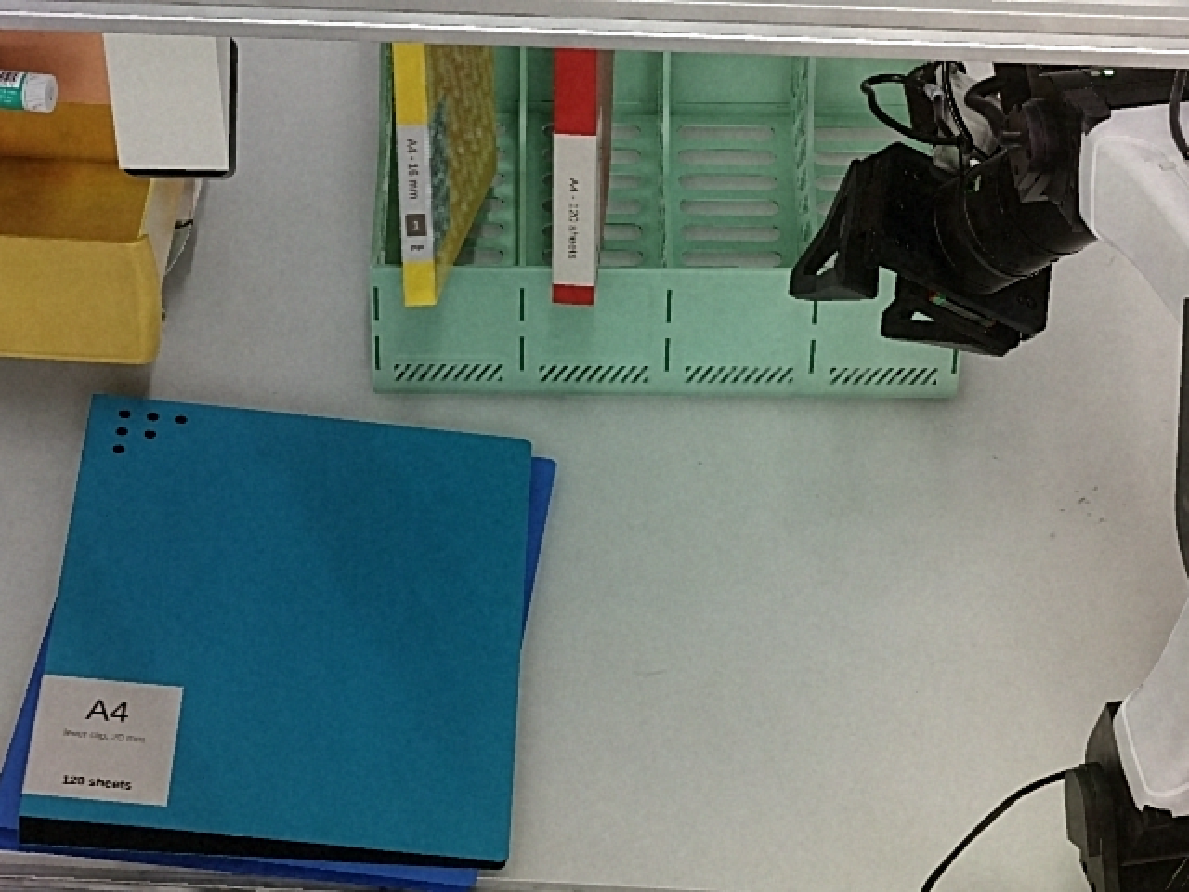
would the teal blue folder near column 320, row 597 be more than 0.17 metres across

yes

